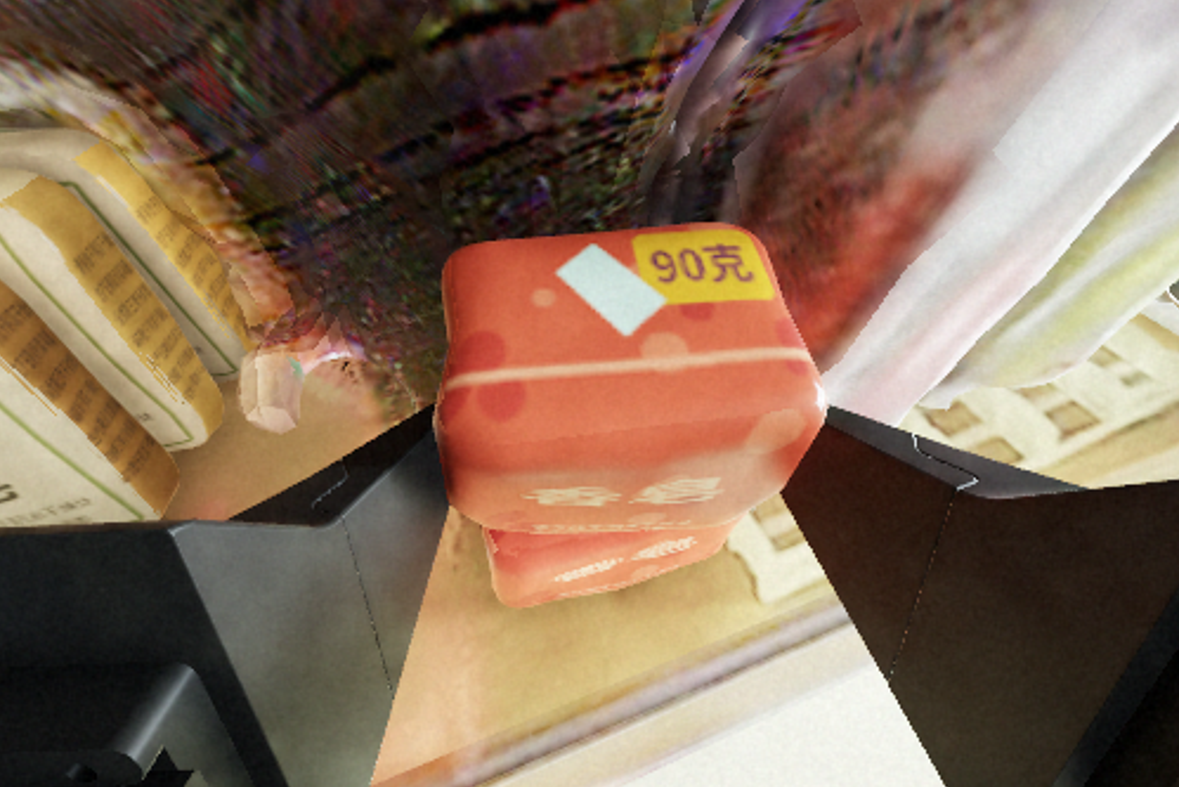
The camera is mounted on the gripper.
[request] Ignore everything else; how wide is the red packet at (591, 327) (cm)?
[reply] 6.1 centimetres
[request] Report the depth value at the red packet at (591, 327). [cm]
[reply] 8.1 centimetres
